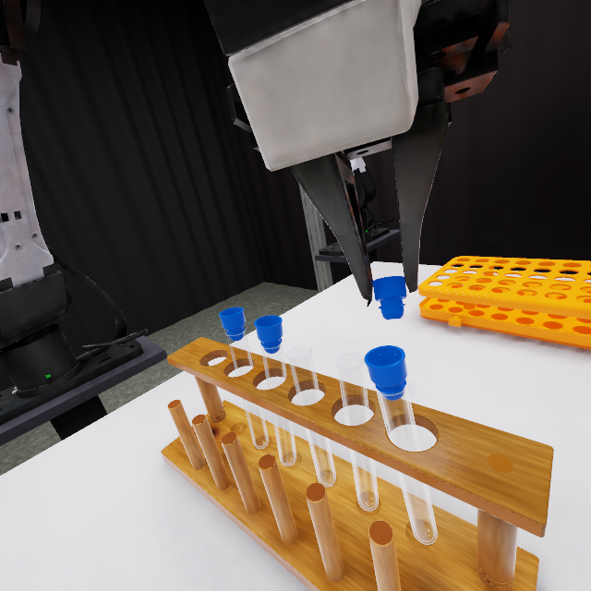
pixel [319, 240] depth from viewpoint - 1543 millimetres
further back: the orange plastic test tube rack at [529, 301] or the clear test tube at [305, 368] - the orange plastic test tube rack
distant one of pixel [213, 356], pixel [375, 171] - pixel [375, 171]
